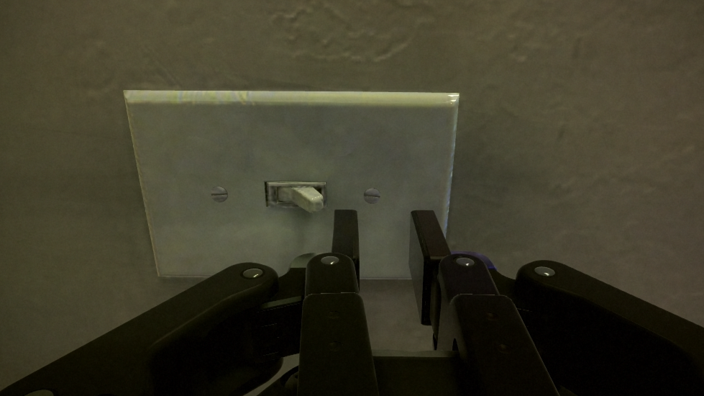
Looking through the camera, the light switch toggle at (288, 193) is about 18 cm away.
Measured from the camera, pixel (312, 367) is 7 cm away.
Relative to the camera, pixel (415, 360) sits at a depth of 8 cm.
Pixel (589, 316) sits 9 cm from the camera.
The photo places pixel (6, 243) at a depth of 19 cm.
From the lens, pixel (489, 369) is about 7 cm away.
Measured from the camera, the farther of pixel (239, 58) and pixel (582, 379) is pixel (239, 58).
